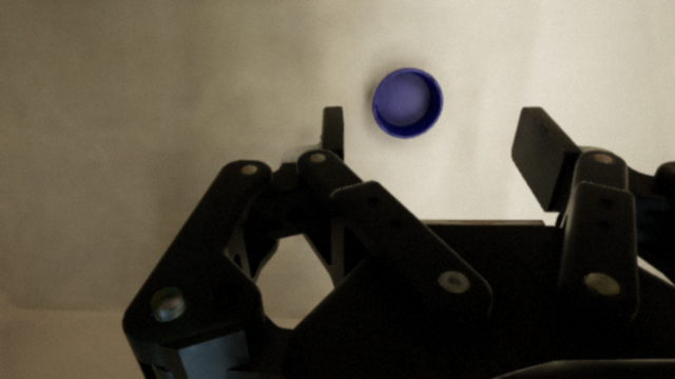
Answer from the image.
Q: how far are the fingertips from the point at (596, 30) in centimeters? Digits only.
9.2
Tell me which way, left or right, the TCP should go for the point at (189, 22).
left
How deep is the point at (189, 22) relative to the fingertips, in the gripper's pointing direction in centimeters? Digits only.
4.1
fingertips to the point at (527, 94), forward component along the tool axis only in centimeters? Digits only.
3.5
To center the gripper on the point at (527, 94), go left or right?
right
